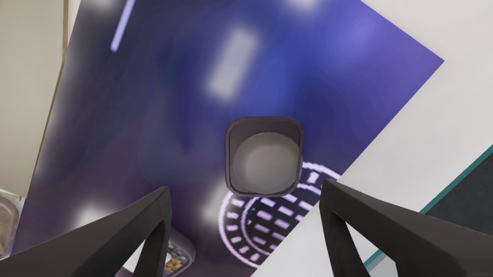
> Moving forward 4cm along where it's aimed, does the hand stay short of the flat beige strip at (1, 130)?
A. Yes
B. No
B.
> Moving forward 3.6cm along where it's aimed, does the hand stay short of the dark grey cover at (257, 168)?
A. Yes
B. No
B.
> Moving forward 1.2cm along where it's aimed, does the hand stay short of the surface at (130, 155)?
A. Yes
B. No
A.
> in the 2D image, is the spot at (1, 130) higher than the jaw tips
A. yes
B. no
A.
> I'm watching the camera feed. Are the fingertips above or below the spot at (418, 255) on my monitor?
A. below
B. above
B.
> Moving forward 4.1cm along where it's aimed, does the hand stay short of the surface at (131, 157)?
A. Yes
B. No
B.
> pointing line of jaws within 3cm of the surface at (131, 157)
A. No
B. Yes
A.
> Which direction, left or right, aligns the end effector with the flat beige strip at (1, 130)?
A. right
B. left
B.
